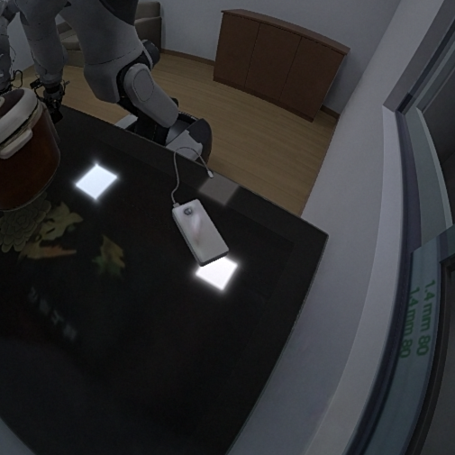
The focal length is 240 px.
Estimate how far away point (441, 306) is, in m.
0.204
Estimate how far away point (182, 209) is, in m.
0.538
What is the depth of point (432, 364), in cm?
17.1
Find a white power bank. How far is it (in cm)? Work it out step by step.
Location: (198, 220)
Opposite edges: (185, 240), (213, 224)
Apparent size = sqrt((213 - 185)^2 + (240 - 224)^2) = 32 px
Actual size ≈ 7.1 cm
Depth = focal length * actual size / apparent size = 240 * 7.1 / 32 = 53.2 cm
